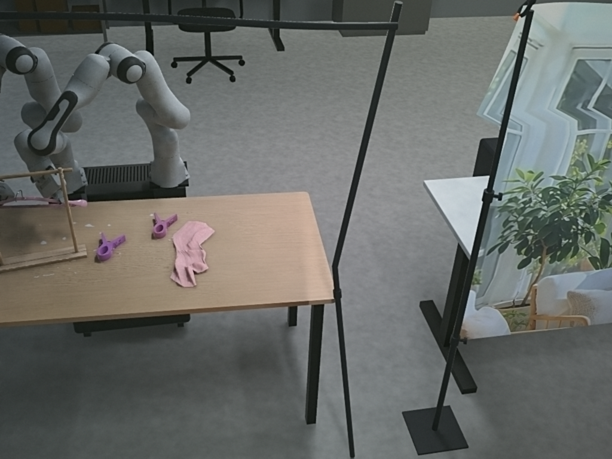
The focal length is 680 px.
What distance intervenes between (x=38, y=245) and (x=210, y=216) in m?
0.677

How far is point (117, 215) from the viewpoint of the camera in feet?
9.252

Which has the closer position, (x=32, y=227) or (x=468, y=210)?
(x=32, y=227)

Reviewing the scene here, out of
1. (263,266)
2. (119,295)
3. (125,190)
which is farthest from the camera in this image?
(125,190)

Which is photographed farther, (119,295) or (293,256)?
(293,256)

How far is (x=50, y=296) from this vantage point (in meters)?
2.400

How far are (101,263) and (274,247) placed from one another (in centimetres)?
65.6

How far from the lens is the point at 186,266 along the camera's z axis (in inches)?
99.86

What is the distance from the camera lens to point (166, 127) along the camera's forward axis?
114.89 inches

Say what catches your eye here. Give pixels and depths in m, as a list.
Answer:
- pink towel [189,237]: 2.707 m
- purple clothes peg [122,238]: 2.657 m
- wooden rack [8,262]: 2.526 m

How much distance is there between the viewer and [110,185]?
10.403ft

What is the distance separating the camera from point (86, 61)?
2480 mm

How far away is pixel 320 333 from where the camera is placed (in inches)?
102.23

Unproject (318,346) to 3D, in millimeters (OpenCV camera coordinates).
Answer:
(47, 452, 2635)

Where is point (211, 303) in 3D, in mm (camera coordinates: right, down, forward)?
(-334, 262, 2401)

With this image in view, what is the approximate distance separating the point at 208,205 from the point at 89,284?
64.9 centimetres

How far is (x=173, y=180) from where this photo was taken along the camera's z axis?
9.822ft

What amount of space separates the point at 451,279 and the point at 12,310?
183.1cm
